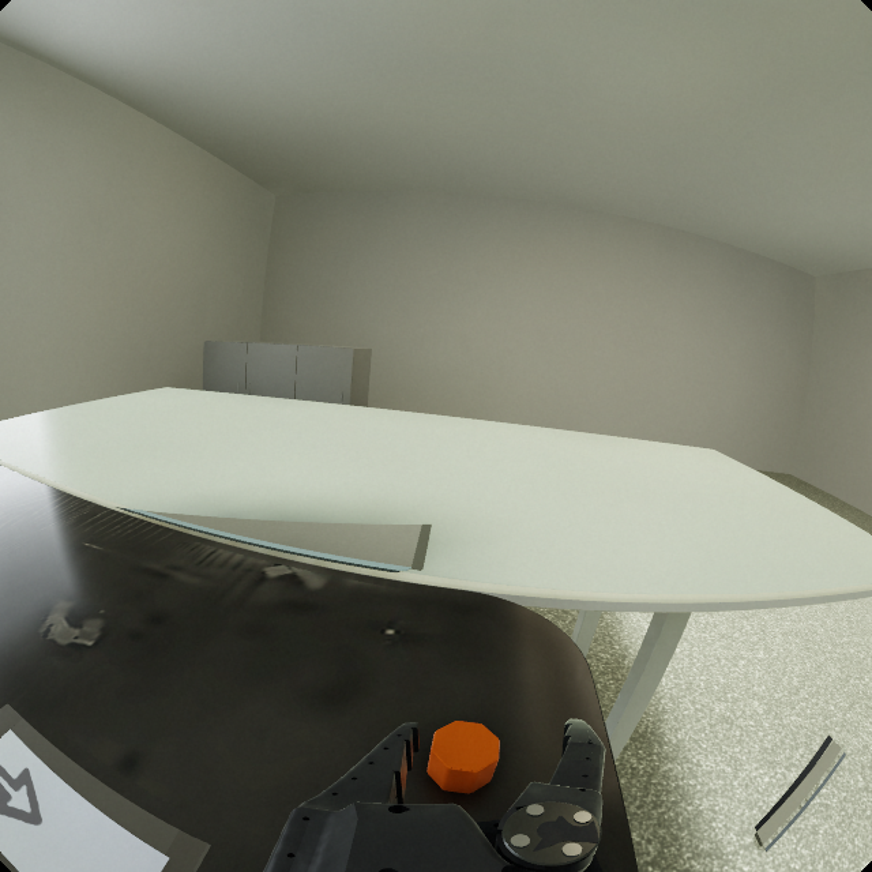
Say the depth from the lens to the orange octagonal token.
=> Roughly 14.2 centimetres
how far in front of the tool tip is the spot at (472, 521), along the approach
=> Roughly 31.2 centimetres
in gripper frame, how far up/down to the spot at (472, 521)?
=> 5.4 centimetres up
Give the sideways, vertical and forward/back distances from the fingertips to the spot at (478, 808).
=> 1.1 centimetres to the right, 5.1 centimetres down and 0.5 centimetres forward
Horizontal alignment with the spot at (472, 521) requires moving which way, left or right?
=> Right
